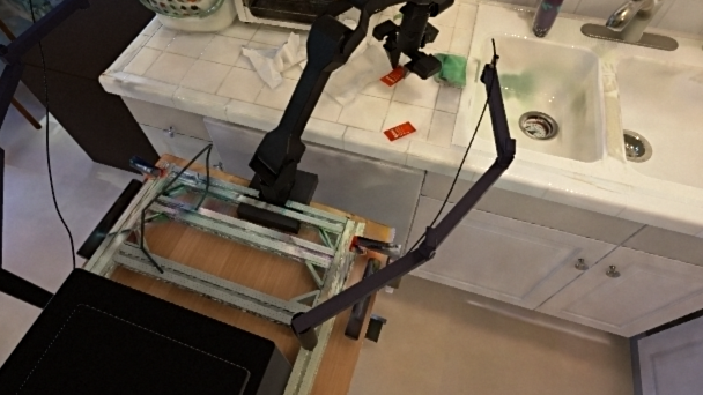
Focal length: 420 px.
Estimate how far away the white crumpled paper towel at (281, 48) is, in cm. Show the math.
True size ≈ 15.2 cm
Opposite edges: (255, 68), (299, 35)
Size in pixels = √((299 − 255)² + (68 − 35)²) = 55 px
Depth = focal length × true size ÷ size in pixels = 420 × 15.2 ÷ 55 = 116.1 cm
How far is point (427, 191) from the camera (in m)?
1.101
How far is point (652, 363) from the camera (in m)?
1.368
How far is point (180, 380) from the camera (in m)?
0.540
